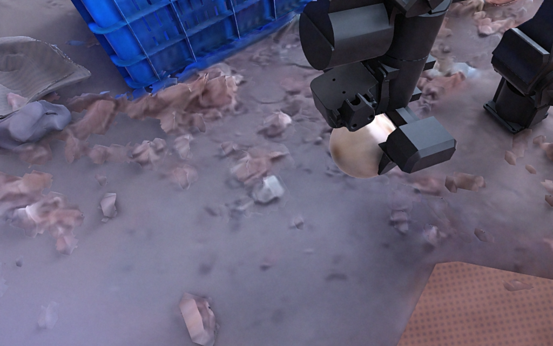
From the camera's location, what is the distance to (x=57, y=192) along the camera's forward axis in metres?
0.70

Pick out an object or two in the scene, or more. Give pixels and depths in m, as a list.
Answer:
- grey rag (26, 118): 0.712 m
- dry onion skin (197, 317): 0.546 m

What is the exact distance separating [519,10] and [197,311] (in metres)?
0.73

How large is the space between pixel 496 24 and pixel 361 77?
0.47m

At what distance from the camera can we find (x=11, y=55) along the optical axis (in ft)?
2.60

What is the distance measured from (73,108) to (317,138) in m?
0.45

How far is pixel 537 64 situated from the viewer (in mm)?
526

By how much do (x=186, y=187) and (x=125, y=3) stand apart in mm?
289

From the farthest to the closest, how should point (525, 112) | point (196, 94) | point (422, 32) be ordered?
point (196, 94) → point (525, 112) → point (422, 32)

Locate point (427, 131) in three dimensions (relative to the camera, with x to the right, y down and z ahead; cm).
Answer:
(14.9, -4.1, 43.5)

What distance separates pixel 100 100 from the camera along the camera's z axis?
0.78 m

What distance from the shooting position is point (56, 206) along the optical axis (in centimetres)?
68.2

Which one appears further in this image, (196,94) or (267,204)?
(196,94)

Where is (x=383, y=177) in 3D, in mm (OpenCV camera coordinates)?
(154, 6, 637)

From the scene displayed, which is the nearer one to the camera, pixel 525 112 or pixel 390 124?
pixel 390 124

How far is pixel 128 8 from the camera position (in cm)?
66.9

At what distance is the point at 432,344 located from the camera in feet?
1.68

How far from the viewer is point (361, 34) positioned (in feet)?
1.18
